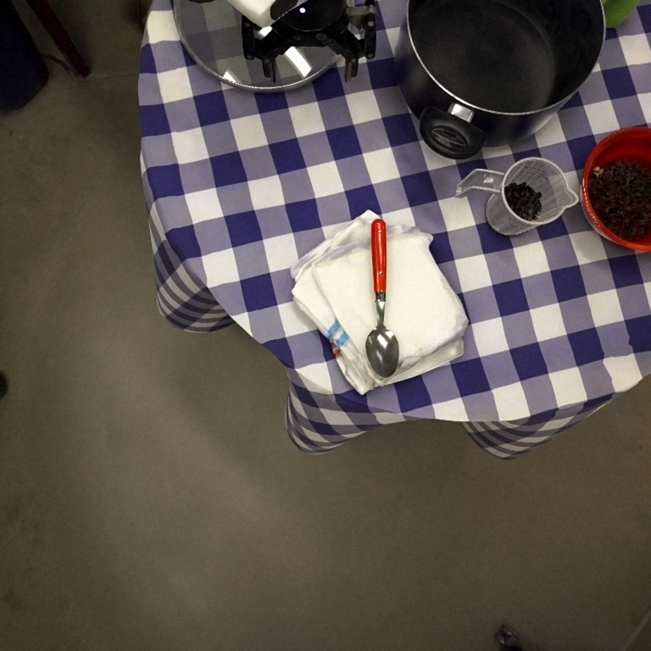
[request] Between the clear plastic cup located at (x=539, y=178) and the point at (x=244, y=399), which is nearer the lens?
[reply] the clear plastic cup located at (x=539, y=178)
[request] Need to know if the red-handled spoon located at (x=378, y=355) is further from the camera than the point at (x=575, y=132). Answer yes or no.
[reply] no
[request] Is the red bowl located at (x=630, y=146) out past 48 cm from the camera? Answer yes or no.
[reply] yes
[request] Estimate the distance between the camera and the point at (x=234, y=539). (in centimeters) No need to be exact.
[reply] about 137 cm
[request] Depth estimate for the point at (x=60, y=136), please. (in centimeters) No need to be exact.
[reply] about 146 cm
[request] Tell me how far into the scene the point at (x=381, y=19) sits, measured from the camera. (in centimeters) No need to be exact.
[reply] about 75 cm
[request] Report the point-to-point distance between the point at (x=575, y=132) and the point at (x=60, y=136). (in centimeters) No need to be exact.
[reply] about 131 cm
